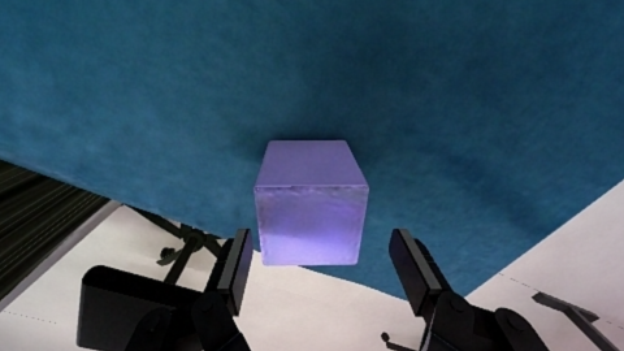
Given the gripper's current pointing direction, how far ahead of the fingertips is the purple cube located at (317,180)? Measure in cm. Around 1.1 centimeters
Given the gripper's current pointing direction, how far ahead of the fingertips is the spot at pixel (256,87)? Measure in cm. Around 7.8 centimeters
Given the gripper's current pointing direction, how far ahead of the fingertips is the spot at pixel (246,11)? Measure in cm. Around 7.9 centimeters
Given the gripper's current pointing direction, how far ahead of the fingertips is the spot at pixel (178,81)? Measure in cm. Around 7.7 centimeters
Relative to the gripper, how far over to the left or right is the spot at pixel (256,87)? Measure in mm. 48 millimeters left
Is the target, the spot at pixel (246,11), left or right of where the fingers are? Left
